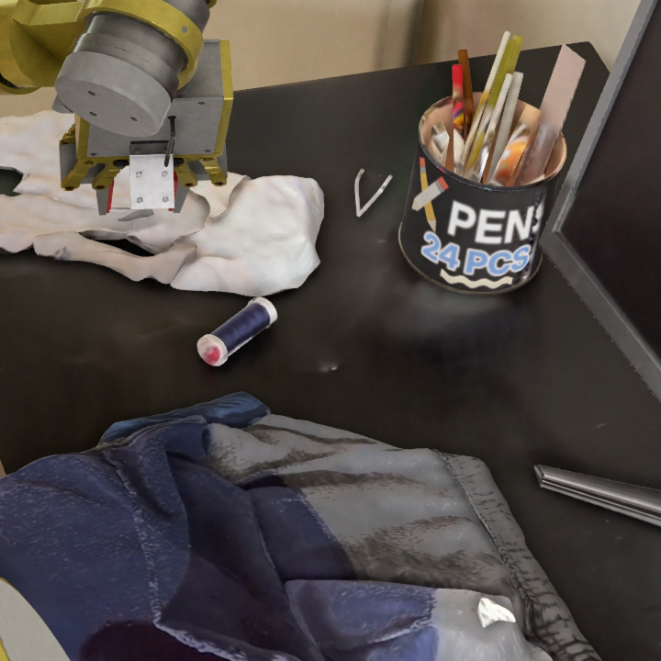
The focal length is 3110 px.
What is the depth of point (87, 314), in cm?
206.9
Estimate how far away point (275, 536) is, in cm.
190.6
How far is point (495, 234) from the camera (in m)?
2.094
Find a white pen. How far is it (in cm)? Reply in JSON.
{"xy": [490, 134], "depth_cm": 212.2}
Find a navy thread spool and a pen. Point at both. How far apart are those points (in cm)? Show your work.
Navy thread spool: at (211, 351), depth ≈ 203.9 cm
Pen: at (459, 71), depth ≈ 211.7 cm
Gap across the image ≈ 25.1 cm
Depth gap = 211.7 − 203.9 = 7.8 cm
Distance = √(gap across the image² + depth gap²) = √(25.1² + 7.8²) = 26.3 cm
